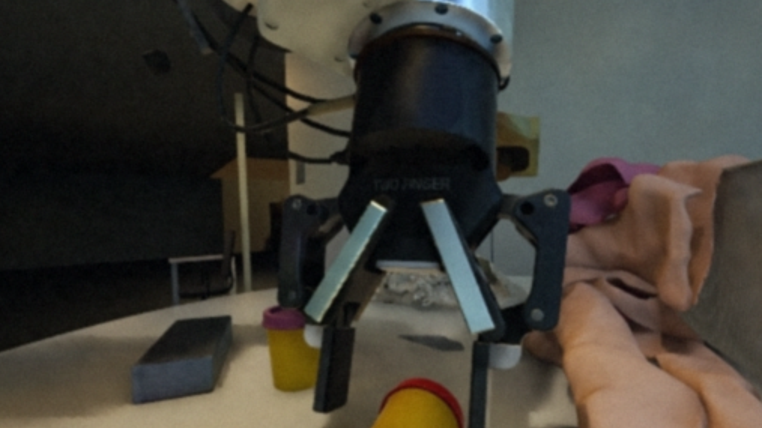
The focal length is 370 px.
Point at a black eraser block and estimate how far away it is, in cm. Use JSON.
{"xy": [188, 365], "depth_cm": 26.5}
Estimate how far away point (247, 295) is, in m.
0.62
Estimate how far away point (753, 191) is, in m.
0.26
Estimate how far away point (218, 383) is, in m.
0.29
